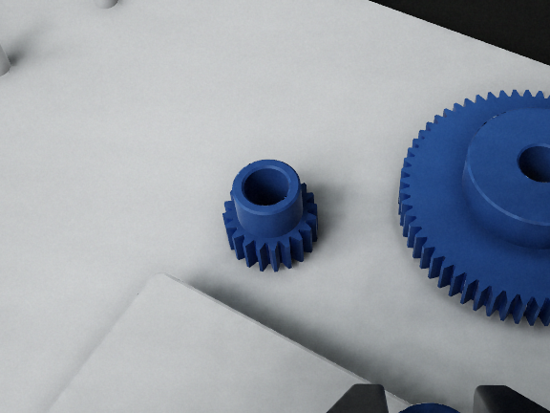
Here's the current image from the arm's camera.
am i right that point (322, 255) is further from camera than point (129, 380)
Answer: Yep
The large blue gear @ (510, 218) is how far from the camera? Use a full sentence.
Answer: The camera sees the large blue gear @ (510, 218) at a depth of 17.3 centimetres.
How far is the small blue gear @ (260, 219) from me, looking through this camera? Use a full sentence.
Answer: The small blue gear @ (260, 219) has a depth from the camera of 17.8 centimetres.
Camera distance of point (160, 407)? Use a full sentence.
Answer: The distance from the camera to point (160, 407) is 16.1 centimetres.
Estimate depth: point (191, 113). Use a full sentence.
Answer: From the viewpoint of this photo, point (191, 113) is 22.1 centimetres away.
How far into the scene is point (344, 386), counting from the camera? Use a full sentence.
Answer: The camera sees point (344, 386) at a depth of 16.0 centimetres.
